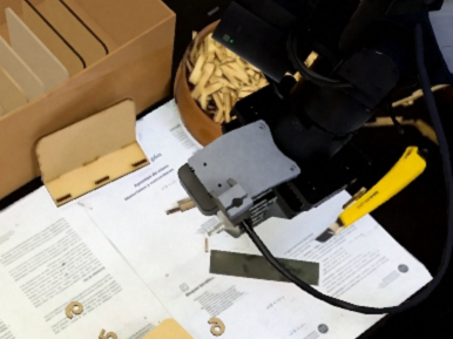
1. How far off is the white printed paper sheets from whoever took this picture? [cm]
77.4
